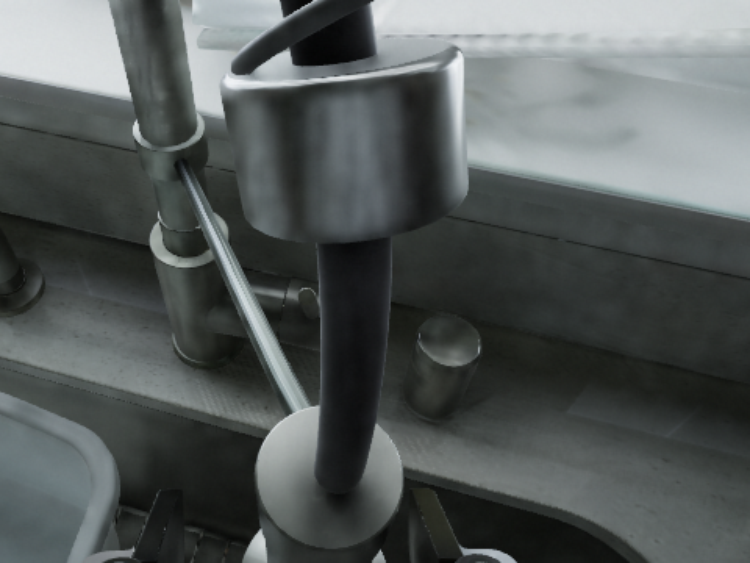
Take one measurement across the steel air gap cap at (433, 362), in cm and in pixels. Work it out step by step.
True span ≈ 4.0 cm
Edges: (411, 352), (470, 380)
Span in pixels = √((470 - 411)² + (380 - 352)²) = 65 px
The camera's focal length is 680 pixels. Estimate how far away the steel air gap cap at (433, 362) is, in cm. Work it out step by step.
Distance = focal length · true span / span in pixels = 680 · 4.0 / 65 = 41.8 cm
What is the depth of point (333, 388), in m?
0.106
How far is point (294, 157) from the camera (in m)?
0.071
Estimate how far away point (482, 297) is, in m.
0.486
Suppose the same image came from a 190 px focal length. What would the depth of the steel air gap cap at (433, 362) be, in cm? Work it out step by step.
Distance = focal length · true span / span in pixels = 190 · 4.0 / 65 = 11.7 cm
